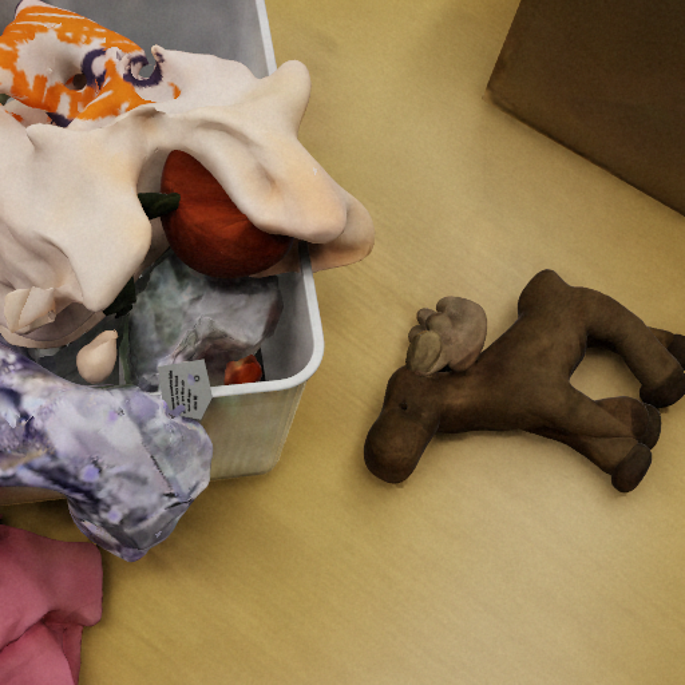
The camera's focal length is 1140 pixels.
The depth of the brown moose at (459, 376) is 70 cm.
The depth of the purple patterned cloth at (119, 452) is 53 cm.
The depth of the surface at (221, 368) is 64 cm.
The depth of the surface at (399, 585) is 68 cm.
